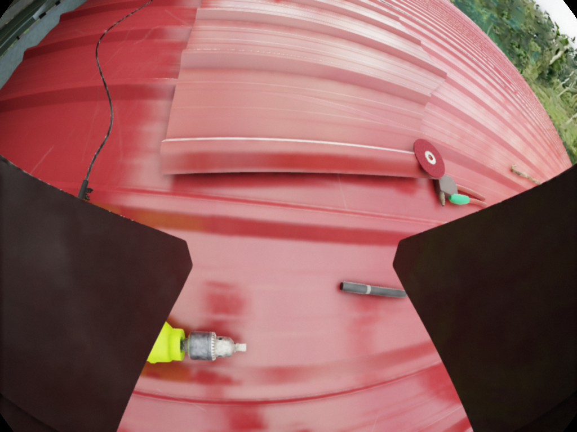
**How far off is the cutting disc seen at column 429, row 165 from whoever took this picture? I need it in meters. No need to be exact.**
roughly 0.47 m

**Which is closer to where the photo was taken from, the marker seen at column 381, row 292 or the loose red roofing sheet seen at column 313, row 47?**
the marker

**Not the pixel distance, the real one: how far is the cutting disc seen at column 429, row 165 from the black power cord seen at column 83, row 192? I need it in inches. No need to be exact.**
roughly 26 in

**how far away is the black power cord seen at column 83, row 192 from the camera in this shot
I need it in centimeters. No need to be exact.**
roughly 27 cm

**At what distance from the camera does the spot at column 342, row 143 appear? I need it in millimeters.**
roughly 448 mm

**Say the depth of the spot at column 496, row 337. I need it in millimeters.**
roughly 31 mm

